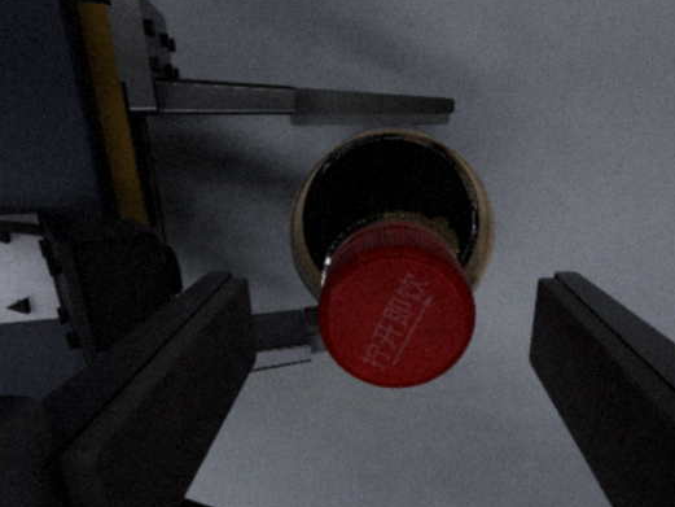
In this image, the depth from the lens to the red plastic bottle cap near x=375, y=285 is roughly 0.082m.
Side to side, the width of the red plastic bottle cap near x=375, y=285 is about 0.029m.
